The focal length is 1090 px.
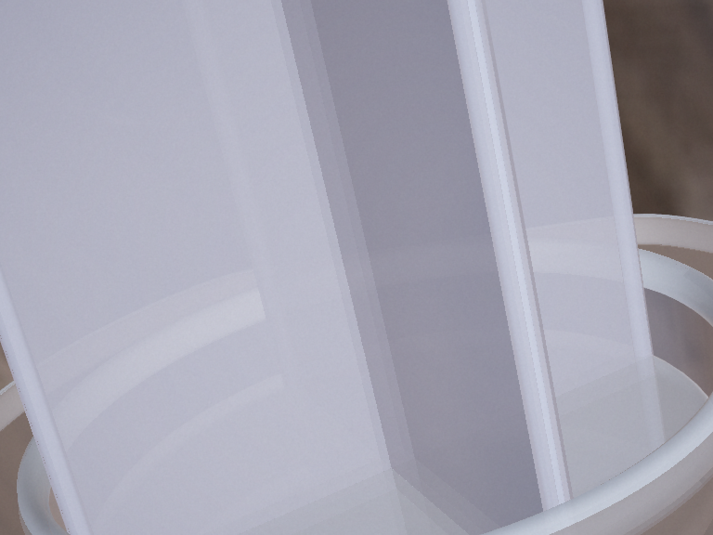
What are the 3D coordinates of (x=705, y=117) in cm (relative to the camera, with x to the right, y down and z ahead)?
(3.4, -1.5, 10.6)

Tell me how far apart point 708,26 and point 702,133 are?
10mm

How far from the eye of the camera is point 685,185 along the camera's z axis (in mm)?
109

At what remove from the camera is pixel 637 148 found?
10.9cm

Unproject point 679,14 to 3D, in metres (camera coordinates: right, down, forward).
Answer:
(0.031, -0.024, 0.104)

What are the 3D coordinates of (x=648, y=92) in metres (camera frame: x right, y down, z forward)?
(0.029, -0.017, 0.107)

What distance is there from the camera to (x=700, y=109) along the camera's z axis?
0.106 meters

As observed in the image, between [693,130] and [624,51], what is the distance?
0.034 ft

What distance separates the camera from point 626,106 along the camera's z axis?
107mm

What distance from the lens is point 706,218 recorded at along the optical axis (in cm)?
11.0

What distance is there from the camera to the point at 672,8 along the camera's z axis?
10.4 centimetres

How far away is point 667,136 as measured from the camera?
108 millimetres

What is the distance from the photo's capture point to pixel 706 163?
0.108 metres

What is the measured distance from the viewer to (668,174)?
0.109 meters
